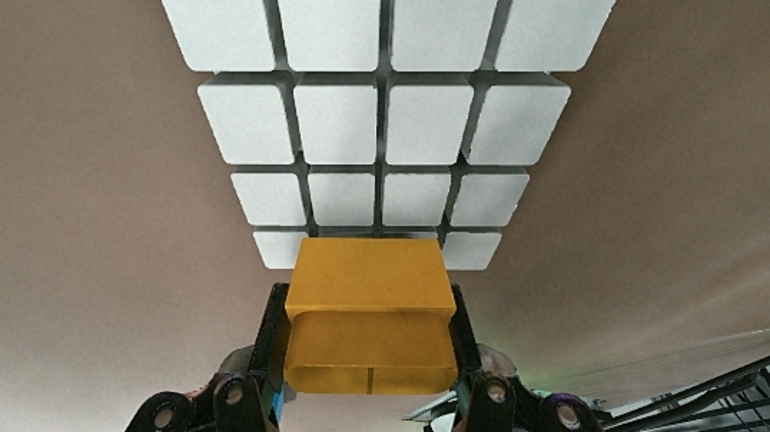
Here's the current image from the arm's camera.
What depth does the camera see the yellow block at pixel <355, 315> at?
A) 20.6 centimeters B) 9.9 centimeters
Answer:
B
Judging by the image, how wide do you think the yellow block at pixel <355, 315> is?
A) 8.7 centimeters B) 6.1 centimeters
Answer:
B
